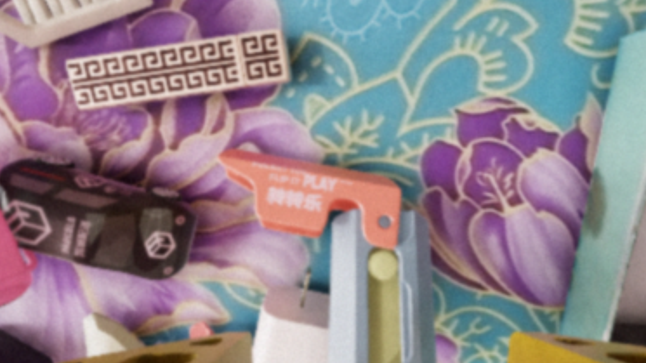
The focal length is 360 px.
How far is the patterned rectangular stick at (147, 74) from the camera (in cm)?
13.2
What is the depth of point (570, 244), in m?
0.16
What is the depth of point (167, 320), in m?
0.17
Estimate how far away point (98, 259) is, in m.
0.13
